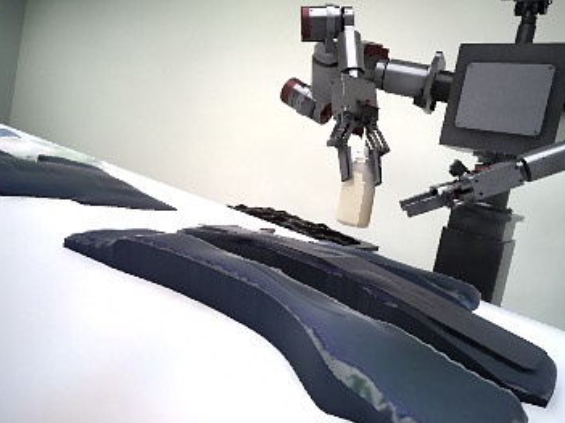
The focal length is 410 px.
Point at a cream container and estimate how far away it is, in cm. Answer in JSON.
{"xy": [353, 203], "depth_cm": 71.3}
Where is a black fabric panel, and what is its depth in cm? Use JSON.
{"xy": [494, 336], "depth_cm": 46.9}
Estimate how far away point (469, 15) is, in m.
1.957
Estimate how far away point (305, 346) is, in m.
0.345
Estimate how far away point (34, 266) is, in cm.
46.9
